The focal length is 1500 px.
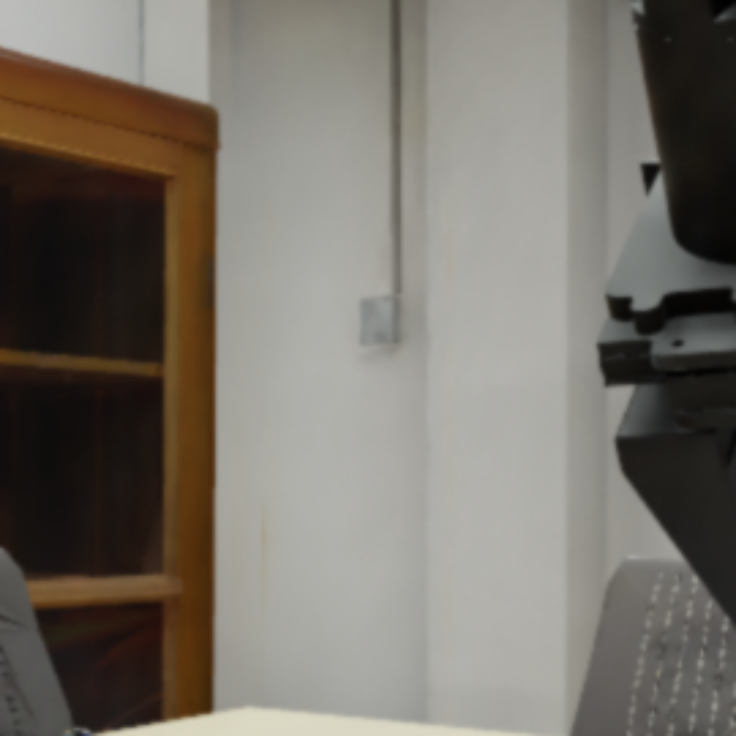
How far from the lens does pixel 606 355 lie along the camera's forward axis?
0.298m

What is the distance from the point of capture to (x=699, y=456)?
0.294m

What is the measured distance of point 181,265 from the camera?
2.082 meters

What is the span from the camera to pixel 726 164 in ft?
0.944
